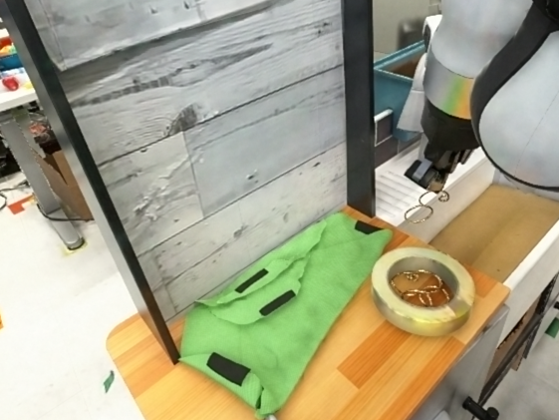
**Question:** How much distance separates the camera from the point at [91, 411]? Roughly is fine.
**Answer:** The depth is 102 cm.

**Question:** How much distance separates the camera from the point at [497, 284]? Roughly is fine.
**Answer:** The depth is 49 cm.

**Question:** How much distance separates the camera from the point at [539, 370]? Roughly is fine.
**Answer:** The depth is 100 cm.

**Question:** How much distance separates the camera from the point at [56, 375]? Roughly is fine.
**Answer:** The depth is 111 cm.

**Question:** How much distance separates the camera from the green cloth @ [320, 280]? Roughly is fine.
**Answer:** The depth is 51 cm.

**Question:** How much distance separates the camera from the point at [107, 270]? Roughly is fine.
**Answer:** The depth is 141 cm.

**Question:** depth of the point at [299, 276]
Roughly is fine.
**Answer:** Close to 51 cm.

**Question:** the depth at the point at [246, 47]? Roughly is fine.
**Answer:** About 39 cm from the camera.

